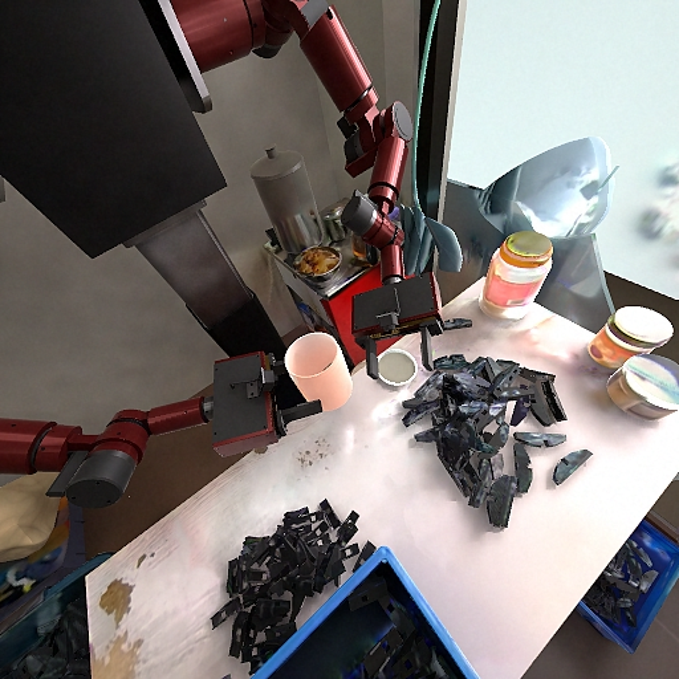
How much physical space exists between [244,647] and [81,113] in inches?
30.80

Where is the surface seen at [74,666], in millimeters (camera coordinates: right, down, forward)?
(-446, 552, 472)

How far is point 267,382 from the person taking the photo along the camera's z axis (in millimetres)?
411

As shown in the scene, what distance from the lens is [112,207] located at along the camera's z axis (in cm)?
47.1

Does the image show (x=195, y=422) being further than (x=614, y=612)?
No

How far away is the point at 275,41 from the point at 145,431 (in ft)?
2.50

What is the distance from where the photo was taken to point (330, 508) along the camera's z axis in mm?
466

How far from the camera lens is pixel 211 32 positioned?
0.47 meters

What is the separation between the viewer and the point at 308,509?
18.75 inches

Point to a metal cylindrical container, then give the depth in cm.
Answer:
(301, 223), 84.7 cm

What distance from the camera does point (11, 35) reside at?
331 millimetres

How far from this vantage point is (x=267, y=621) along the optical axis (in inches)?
15.13

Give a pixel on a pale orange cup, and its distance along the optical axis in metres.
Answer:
(308,366), 0.485 metres

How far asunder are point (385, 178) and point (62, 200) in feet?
1.74

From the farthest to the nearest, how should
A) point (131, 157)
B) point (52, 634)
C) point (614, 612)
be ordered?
point (614, 612) > point (52, 634) > point (131, 157)

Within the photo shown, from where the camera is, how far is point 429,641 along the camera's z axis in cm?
31.3

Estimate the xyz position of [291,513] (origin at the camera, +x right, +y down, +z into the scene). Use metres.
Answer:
(-0.082, 0.294, 0.472)

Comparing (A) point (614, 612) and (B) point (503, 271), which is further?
(A) point (614, 612)

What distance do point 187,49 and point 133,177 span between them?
0.21 m

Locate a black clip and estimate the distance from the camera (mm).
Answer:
(303, 588), 385 mm
